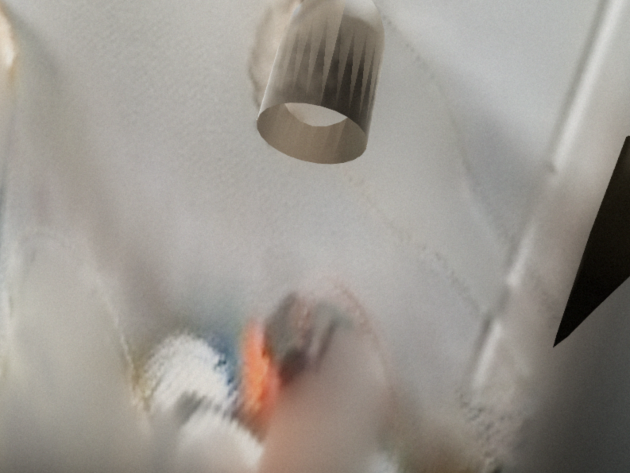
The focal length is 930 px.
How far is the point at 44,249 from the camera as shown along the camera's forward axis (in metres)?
0.433

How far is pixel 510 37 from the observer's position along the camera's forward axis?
0.394m

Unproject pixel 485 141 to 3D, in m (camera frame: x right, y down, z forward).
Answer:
(0.075, -0.042, 0.412)

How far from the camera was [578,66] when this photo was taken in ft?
1.309

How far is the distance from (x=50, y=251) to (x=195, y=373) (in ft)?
0.305

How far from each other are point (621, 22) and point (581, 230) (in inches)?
3.75

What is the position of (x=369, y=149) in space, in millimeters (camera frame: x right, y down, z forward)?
(24, -39, 414)

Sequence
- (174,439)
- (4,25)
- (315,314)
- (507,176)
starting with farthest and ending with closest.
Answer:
(174,439)
(315,314)
(507,176)
(4,25)

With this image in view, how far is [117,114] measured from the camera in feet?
1.337

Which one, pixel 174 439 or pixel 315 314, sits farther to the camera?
pixel 174 439

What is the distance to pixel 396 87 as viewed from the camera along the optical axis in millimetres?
403

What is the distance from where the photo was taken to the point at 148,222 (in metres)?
0.428

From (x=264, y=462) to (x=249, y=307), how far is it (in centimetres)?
8.9

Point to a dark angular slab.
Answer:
(627, 250)

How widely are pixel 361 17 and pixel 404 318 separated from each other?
0.482ft

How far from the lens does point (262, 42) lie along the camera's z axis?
395 millimetres

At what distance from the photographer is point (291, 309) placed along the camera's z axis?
446mm
